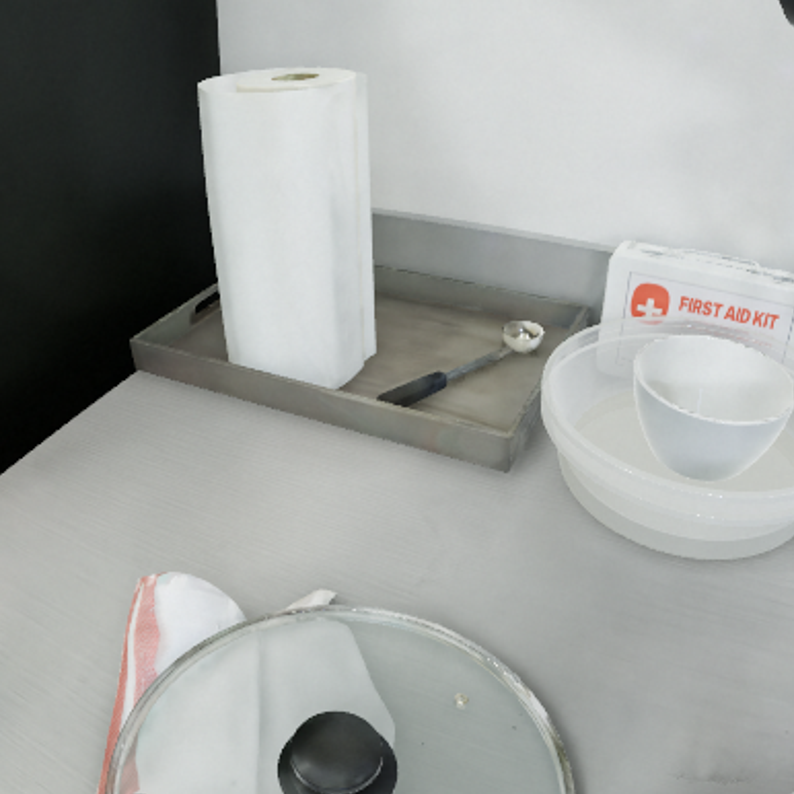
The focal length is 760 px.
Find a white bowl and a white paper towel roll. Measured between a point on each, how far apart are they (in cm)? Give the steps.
White bowl: pixel (681, 393), depth ~ 61.9 cm
White paper towel roll: pixel (307, 225), depth ~ 61.3 cm
Gap across the image ~ 34.5 cm
Depth gap = 61.9 - 61.3 = 0.6 cm
Distance = sqrt(gap across the image**2 + depth gap**2) = sqrt(34.5**2 + 0.6**2) = 34.5 cm
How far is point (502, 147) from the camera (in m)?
0.761
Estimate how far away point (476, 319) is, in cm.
82.8
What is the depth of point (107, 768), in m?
0.360
